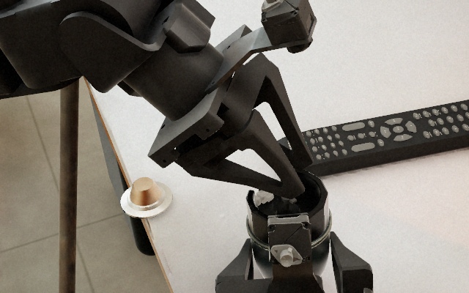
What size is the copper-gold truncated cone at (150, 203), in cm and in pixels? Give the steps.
Physical span ≈ 3.5 cm
Edge pixels: (131, 186), (161, 213)
Apparent span = sqrt((161 - 131)^2 + (213 - 186)^2) = 40 px
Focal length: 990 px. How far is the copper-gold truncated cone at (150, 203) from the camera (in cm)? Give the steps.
Distance = focal length * physical span / apparent span = 990 * 3.5 / 40 = 86.6 cm
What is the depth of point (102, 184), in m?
1.983
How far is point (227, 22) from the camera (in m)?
1.062
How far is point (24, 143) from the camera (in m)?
2.105
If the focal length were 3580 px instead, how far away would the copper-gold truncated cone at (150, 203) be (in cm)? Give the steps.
Distance = focal length * physical span / apparent span = 3580 * 3.5 / 40 = 313.2 cm
